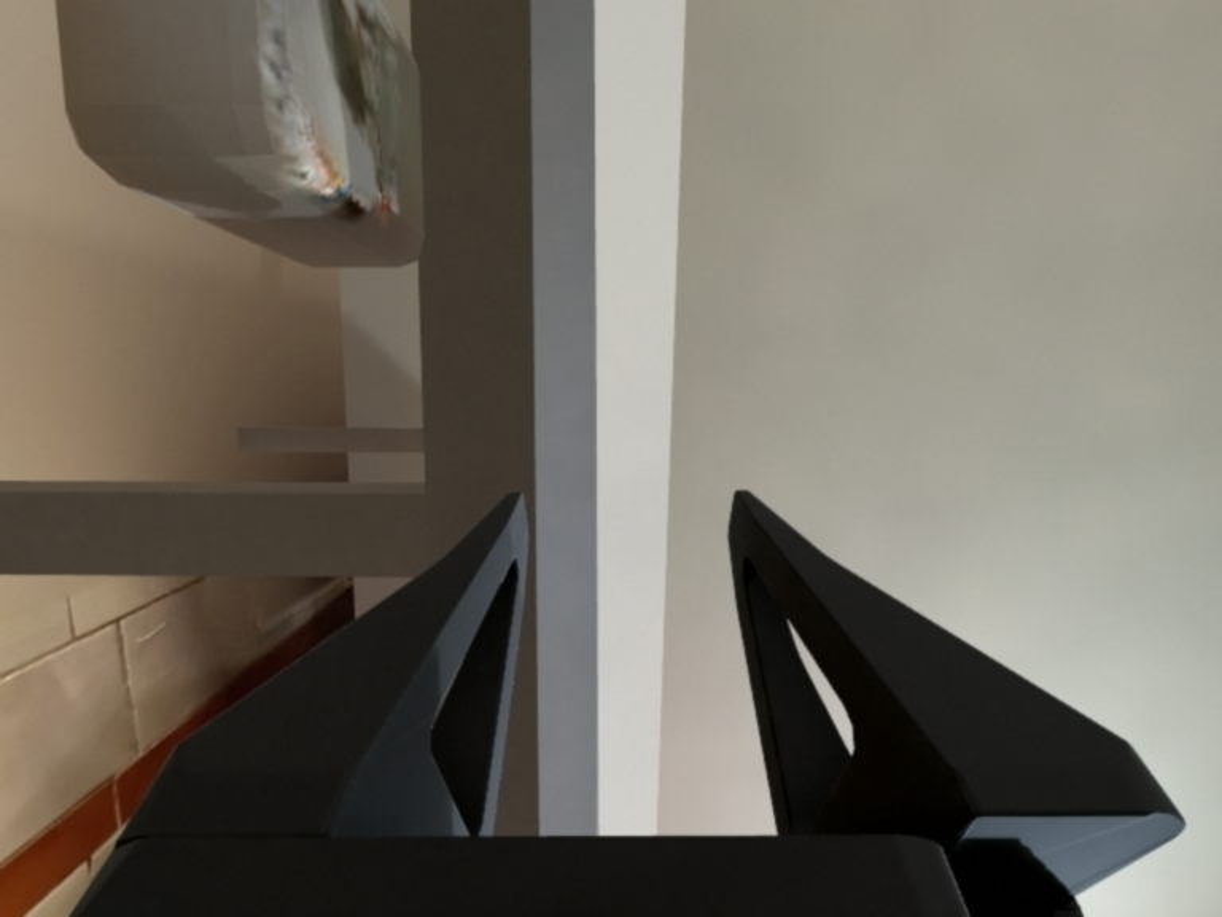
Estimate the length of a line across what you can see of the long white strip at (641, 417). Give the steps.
Real span ≈ 1.6 cm
Edge pixels: (597, 417), (671, 417)
Span in the image = 671 - 597 = 74 px
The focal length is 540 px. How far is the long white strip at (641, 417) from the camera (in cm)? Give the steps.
Depth = focal length · real span / span in the image = 540 · 1.6 / 74 = 11.7 cm
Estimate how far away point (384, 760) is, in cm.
5.4
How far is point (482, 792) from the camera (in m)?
0.093
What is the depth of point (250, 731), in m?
0.053
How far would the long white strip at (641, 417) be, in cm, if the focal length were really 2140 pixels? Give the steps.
Depth = focal length · real span / span in the image = 2140 · 1.6 / 74 = 46.3 cm
